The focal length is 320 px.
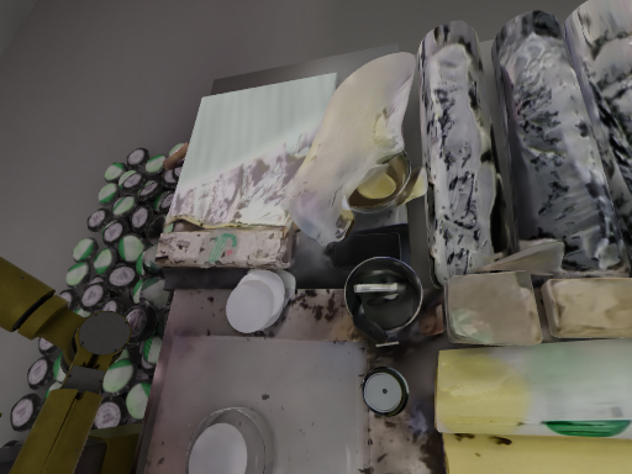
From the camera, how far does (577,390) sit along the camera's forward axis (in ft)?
1.920

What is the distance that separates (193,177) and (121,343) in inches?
26.06

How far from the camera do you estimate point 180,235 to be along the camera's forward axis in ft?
3.128

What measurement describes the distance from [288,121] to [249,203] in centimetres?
31.0

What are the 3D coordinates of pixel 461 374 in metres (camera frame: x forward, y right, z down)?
(0.647, 0.291, 0.276)

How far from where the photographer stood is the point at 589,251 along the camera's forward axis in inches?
26.09

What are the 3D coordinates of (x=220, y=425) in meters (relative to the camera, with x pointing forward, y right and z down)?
(0.704, -0.209, 0.411)

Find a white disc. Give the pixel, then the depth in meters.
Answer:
[253,298], 0.829 meters

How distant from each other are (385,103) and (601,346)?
2.407 feet

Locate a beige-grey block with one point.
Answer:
[512,305]

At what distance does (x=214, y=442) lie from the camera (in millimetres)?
690

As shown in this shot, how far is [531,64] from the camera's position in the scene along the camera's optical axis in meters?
0.934

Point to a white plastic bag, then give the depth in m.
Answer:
(373, 91), 0.927 m

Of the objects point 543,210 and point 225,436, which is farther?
point 543,210

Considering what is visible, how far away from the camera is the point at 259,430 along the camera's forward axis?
0.683 metres

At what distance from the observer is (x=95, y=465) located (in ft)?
2.422

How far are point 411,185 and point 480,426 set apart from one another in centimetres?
55.2

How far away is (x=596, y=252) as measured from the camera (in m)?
0.659

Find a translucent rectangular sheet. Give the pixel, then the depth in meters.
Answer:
(284,382), 0.738 meters

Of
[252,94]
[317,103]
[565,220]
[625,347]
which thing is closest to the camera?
[625,347]

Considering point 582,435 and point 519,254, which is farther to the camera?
point 519,254
